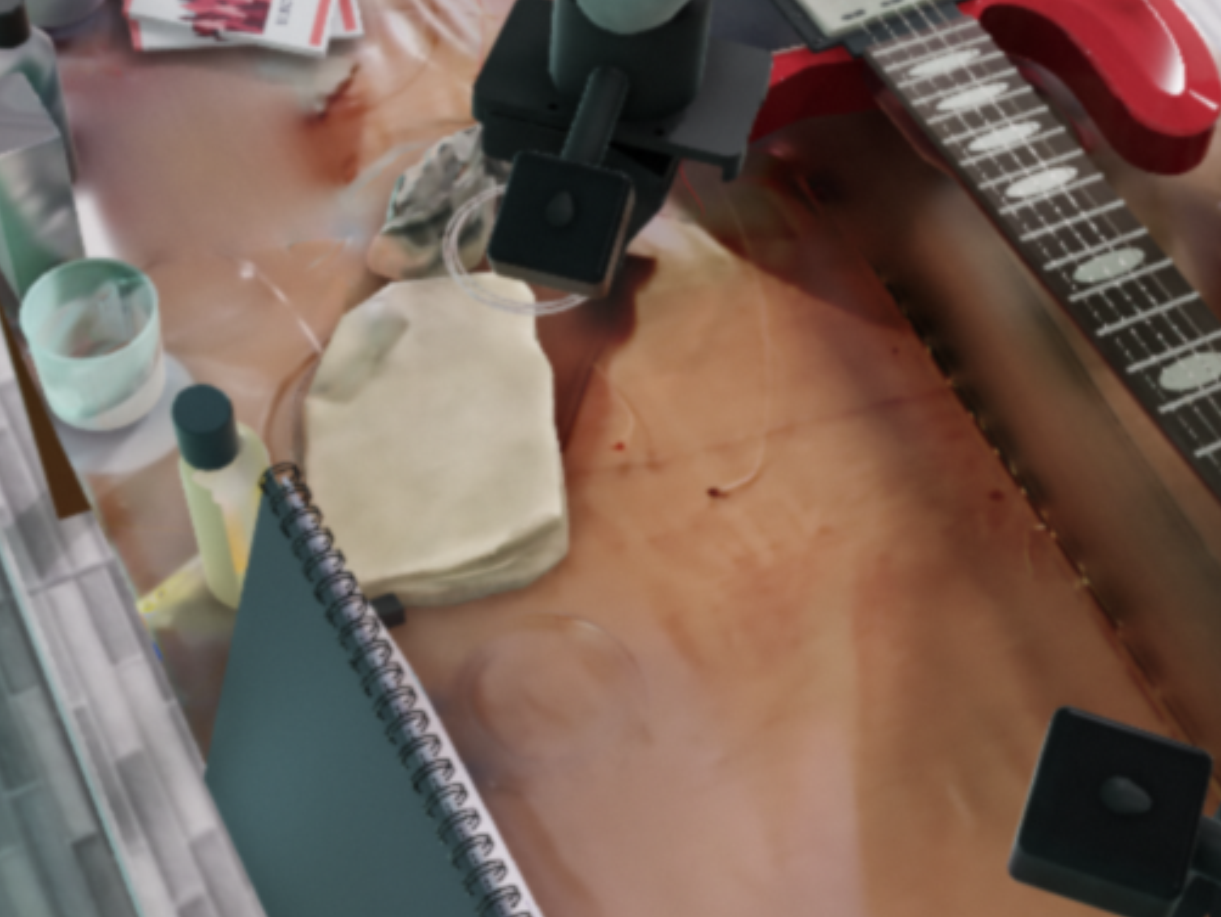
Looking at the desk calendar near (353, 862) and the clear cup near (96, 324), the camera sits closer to the desk calendar.
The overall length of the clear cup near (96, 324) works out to 6.9 cm.
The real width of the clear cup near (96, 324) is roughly 4.8 cm.
